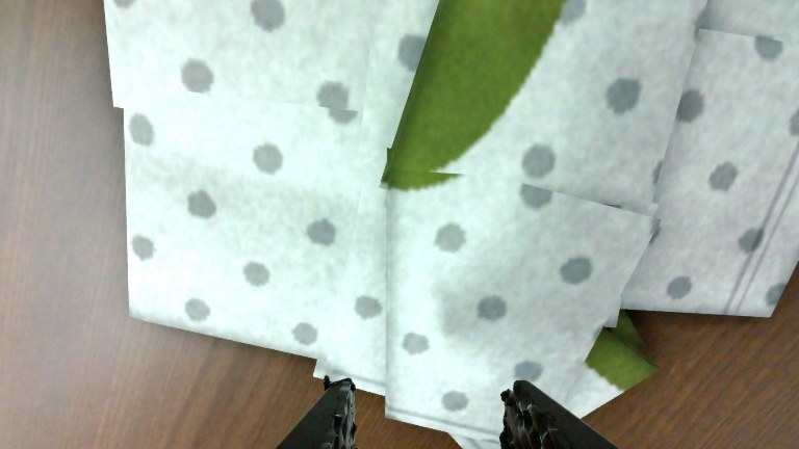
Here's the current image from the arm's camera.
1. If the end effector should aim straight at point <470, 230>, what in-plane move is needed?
right 12 mm, up 33 mm
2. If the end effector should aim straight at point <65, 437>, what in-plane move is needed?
left 143 mm, down 63 mm
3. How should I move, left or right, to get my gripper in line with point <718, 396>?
right
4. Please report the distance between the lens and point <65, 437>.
145 mm
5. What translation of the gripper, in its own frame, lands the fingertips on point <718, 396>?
right 118 mm, down 44 mm, forward 47 mm
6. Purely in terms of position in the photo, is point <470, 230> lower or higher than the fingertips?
higher
